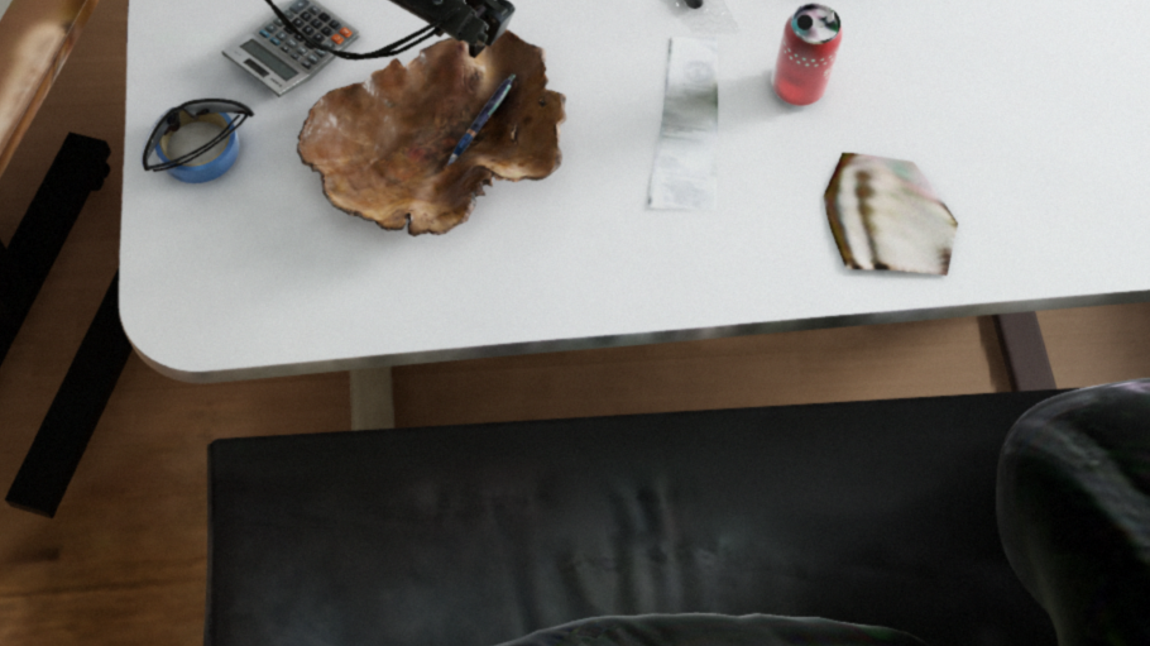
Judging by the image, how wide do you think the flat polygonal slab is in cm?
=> 14 centimeters
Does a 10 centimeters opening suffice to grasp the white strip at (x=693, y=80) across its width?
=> yes
